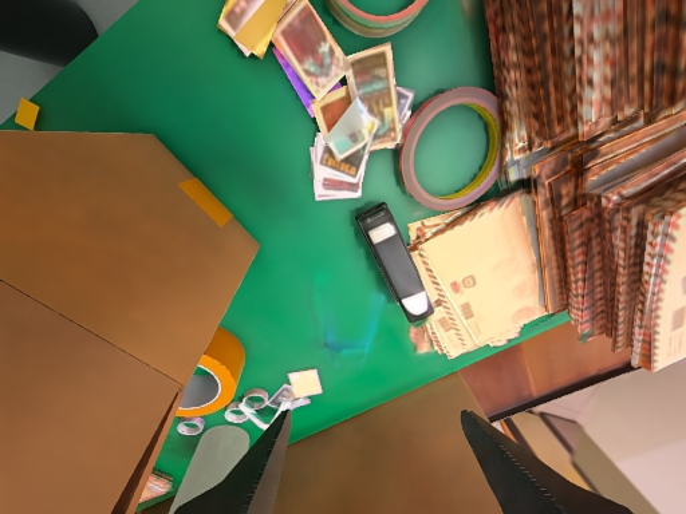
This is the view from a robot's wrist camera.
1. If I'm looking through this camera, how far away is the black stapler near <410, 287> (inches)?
About 8.8 inches.
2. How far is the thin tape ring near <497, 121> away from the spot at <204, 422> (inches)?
That's roughly 20.3 inches.
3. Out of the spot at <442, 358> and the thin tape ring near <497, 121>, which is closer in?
The thin tape ring near <497, 121> is closer to the camera.
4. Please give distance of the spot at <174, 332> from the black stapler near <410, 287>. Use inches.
The distance is about 7.1 inches.
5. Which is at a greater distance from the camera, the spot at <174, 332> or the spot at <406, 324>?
I'd go with the spot at <406, 324>.
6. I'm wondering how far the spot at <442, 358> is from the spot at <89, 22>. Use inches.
Estimated: 36.0 inches.
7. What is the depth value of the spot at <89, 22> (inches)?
It's about 18.9 inches away.
